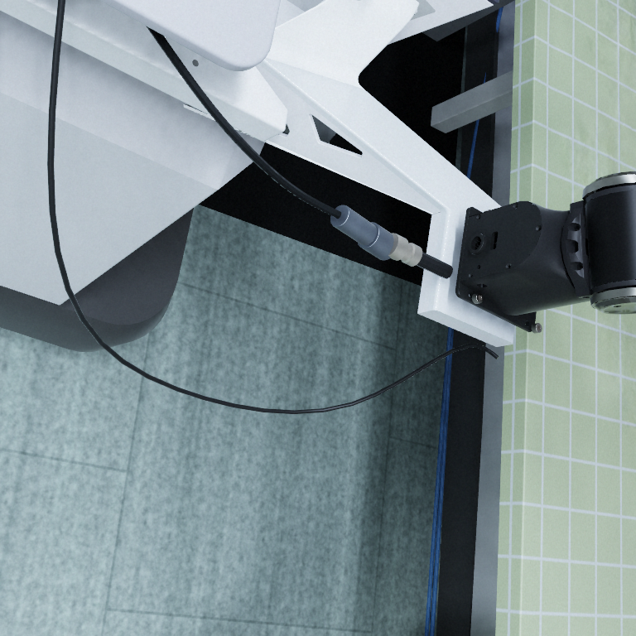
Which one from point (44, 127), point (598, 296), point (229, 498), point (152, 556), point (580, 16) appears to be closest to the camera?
point (598, 296)

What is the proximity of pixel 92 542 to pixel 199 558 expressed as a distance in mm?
179

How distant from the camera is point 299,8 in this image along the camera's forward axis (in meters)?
0.872

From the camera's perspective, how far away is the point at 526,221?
744mm

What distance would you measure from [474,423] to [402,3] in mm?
1054

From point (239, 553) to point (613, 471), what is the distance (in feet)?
2.395

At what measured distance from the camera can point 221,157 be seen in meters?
0.949

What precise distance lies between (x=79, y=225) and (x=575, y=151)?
1.716 feet

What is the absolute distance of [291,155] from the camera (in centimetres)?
172.2

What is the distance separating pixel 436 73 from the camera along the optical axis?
1990mm

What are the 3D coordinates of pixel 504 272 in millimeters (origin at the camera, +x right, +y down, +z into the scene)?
(142, -34, 746)

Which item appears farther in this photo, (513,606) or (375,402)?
(375,402)

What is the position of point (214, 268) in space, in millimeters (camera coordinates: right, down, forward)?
(-169, -80, 1589)

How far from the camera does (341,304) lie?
174.3 cm

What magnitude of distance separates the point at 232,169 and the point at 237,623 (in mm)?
830

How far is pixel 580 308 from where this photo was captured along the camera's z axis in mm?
986

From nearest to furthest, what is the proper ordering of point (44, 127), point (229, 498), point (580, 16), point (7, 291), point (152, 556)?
point (44, 127)
point (580, 16)
point (7, 291)
point (152, 556)
point (229, 498)

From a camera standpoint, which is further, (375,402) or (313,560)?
(375,402)

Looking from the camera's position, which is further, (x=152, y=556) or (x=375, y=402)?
(x=375, y=402)

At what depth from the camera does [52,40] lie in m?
0.843

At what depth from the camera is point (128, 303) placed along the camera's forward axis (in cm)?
126.4

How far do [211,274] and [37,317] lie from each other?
1.344 ft

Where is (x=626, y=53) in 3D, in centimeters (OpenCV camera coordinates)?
(35.1, -30.1, 111.2)
